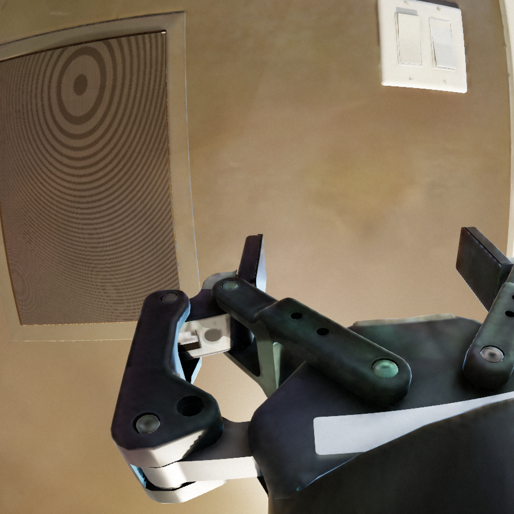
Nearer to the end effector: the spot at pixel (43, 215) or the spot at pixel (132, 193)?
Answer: spot at pixel (132, 193)
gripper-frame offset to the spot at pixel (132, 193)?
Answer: left by 19.6 cm / down by 4.4 cm / forward by 20.6 cm
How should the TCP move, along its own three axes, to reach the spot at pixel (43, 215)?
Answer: left by 30.5 cm / down by 5.9 cm / forward by 18.5 cm
